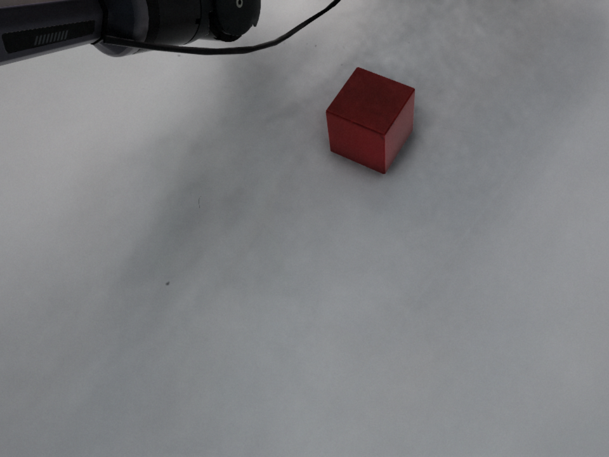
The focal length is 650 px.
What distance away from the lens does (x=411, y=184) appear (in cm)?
50.2

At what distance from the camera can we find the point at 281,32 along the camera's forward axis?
596mm

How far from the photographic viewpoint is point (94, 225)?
0.51 metres

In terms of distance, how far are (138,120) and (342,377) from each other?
28.4 centimetres

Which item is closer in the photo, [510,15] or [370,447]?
[370,447]

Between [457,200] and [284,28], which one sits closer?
[457,200]

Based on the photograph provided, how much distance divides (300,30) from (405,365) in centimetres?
32.3

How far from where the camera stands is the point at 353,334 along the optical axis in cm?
44.7

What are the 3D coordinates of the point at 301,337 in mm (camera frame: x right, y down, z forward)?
(-2, 75, 449)

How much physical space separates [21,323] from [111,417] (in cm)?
10.4

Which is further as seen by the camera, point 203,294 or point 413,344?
point 203,294

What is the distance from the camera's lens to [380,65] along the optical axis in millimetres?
565

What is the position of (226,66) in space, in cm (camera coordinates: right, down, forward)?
(-6.9, -14.3, 58.2)

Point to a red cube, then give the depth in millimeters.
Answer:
(388, 108), 478 millimeters

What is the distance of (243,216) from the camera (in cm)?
50.3

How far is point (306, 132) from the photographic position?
1.760 ft

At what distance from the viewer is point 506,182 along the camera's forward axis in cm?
49.4

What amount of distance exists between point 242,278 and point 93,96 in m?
0.23
